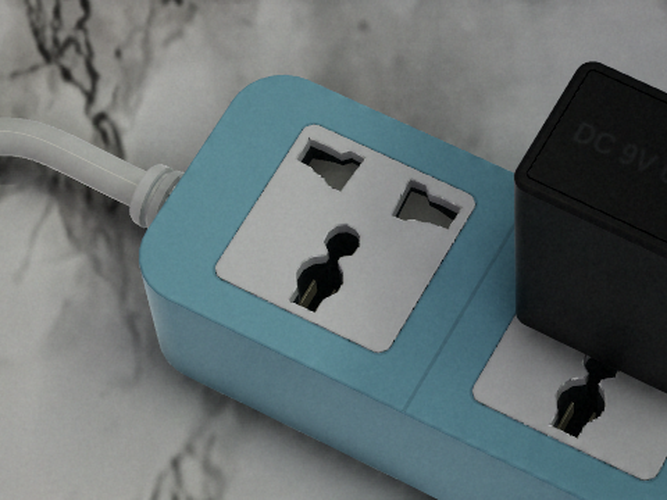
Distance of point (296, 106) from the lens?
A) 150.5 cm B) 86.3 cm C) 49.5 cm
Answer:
C
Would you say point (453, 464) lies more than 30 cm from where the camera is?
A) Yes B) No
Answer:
A
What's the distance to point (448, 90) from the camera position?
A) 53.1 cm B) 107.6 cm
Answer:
A
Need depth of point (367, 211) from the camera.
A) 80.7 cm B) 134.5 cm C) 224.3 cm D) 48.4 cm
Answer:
D
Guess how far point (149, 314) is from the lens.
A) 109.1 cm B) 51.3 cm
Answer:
B
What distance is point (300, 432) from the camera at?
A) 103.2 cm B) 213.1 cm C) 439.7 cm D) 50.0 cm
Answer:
D
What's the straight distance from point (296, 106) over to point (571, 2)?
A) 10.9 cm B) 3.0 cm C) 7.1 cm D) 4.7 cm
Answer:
C
